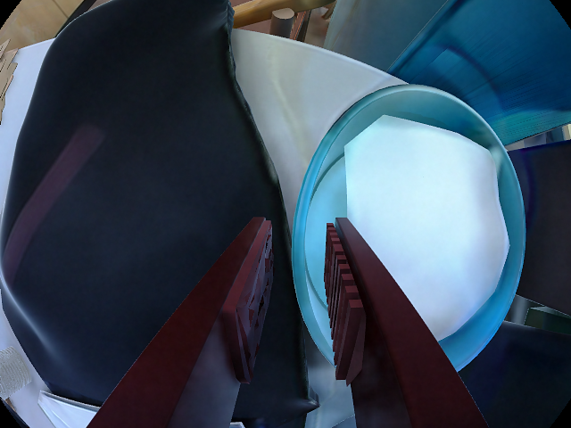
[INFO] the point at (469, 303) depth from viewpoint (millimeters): 96
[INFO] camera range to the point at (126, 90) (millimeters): 99
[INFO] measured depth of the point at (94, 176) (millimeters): 96
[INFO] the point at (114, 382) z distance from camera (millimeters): 102
